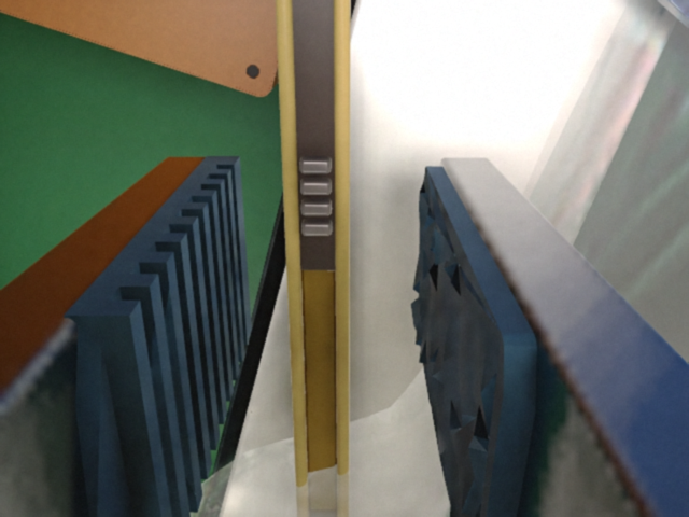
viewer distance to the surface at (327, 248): 10.0 centimetres
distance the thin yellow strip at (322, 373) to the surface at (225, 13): 50.6 centimetres
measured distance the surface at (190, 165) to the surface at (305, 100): 2.7 centimetres
